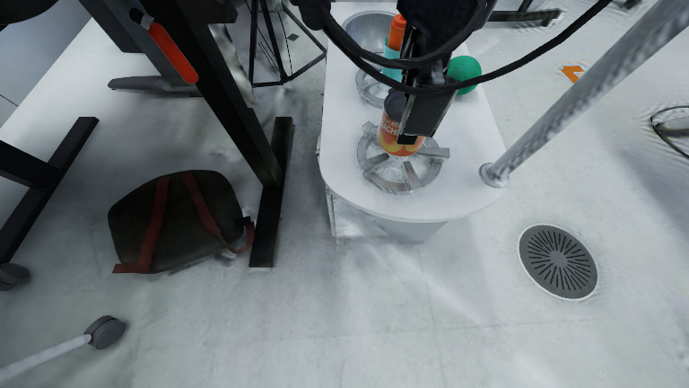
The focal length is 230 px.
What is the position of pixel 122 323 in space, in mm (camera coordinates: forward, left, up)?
(625, 600, -350)

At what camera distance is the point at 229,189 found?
773 mm

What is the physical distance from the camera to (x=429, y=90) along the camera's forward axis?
164mm

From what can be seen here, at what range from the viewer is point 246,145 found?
0.59m

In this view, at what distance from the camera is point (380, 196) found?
335 mm

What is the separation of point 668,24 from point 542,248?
0.78 metres

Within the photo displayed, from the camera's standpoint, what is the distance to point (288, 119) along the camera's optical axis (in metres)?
0.95

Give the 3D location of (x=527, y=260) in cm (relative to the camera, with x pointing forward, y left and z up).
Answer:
(72.7, -57.7, -21.0)

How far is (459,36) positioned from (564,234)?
961 millimetres

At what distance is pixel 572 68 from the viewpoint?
3.854 ft

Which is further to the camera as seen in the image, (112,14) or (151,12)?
(112,14)

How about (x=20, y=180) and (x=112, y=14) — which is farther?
(x=112, y=14)

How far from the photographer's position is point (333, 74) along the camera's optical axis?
1.499ft

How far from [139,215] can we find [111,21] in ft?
3.41

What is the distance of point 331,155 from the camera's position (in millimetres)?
368

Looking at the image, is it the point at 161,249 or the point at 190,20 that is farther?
the point at 161,249

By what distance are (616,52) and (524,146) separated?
110mm
